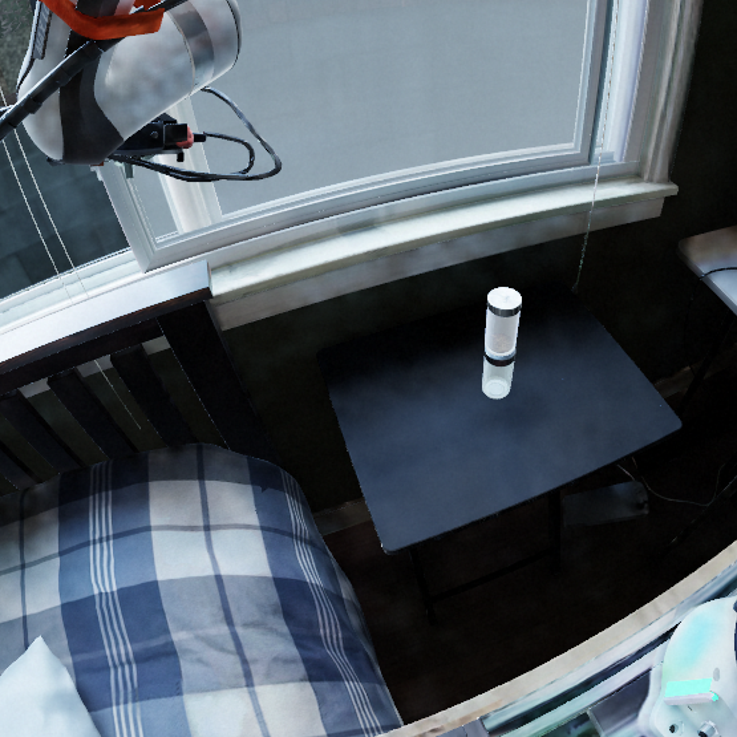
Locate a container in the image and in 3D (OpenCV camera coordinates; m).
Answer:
(497, 341), at (0.168, -0.035, 0.641)

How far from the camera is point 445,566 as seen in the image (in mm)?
1228

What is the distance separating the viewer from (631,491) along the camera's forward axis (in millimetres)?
1255

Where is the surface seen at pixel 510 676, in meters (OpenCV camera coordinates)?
(0.325, 0.741, 1.011)

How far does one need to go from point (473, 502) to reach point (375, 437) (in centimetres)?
17.0

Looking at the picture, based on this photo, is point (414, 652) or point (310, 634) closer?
point (310, 634)

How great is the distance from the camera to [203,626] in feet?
1.733

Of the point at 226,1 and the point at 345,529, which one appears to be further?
the point at 345,529

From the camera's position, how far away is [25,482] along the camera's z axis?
72.2cm

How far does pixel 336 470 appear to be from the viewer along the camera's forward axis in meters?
1.134

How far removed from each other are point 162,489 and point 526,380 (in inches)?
22.20

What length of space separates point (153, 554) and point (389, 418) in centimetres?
38.3

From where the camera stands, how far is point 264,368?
0.841m

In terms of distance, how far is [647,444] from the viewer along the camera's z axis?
2.087 ft

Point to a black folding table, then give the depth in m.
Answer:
(525, 450), 0.661 m

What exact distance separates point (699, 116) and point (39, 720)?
1.369 meters

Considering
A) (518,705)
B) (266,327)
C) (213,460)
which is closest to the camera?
(518,705)

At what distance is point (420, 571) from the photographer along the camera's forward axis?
1023mm

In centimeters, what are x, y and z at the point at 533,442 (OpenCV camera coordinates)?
(22.9, 10.5, 66.8)
